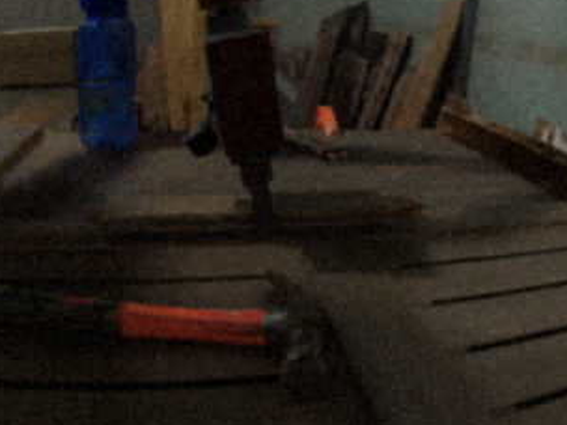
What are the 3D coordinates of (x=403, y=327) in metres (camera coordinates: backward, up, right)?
(-0.316, -0.077, 0.079)

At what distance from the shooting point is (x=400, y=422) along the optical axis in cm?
23.7

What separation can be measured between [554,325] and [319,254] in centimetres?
19.7

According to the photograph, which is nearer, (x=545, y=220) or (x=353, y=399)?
(x=353, y=399)

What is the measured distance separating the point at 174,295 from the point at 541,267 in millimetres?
315

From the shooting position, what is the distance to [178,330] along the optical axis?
29.2 centimetres

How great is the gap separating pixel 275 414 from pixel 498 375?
13.8cm

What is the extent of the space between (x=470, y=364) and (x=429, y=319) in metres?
0.05

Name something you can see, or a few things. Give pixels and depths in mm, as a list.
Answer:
- blue water bottle [101,43]: 654 mm
- long wooden bar [211,209]: 428 mm

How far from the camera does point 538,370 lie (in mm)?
274

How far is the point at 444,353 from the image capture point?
289 mm

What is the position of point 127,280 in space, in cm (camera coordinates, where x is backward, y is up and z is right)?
(-36.8, -5.3, -12.0)

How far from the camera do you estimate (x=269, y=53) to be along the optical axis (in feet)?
1.05

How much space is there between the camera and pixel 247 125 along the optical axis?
0.34 m

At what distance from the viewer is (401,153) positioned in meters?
0.78

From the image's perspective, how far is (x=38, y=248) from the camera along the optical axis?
39.9 centimetres

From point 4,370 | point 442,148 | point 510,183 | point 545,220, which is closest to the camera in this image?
point 4,370

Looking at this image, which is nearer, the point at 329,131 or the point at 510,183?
the point at 510,183
